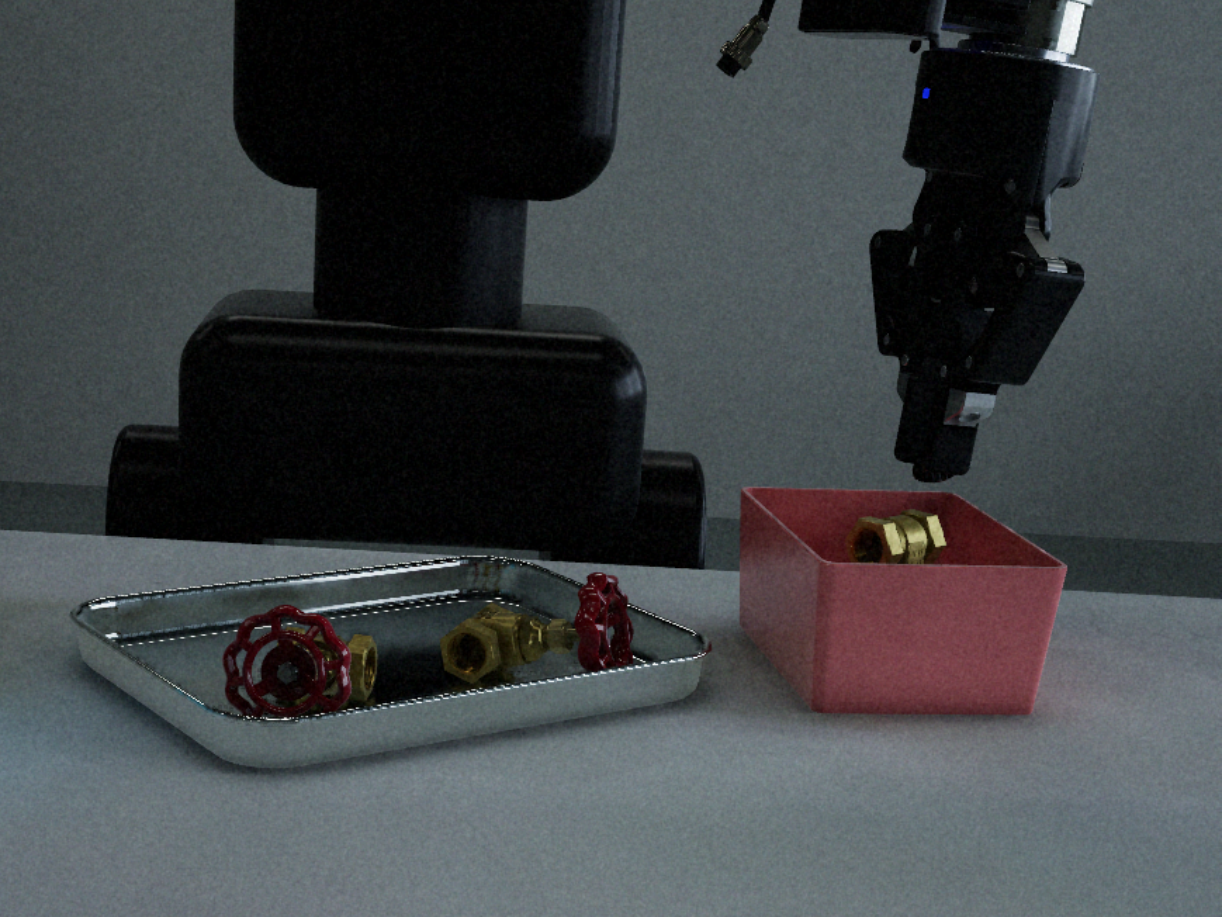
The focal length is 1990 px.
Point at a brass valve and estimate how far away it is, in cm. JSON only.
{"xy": [498, 626], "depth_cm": 82.3}
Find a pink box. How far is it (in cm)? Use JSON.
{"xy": [876, 654], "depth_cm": 81.2}
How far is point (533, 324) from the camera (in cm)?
115.6
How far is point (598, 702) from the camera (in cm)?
79.4
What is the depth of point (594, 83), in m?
1.078
